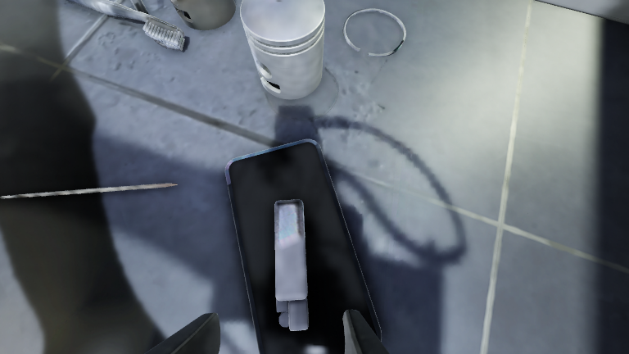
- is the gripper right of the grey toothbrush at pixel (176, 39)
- Yes
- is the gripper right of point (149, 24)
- Yes
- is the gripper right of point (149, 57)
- Yes
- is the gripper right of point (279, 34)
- Yes
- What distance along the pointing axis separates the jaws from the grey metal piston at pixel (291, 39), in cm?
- About 9.1 cm, forward only.
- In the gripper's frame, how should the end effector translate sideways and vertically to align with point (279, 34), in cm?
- The gripper should go 1.1 cm to the left and 12.7 cm up.
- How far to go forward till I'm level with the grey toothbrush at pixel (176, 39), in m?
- Approximately 0.157 m.
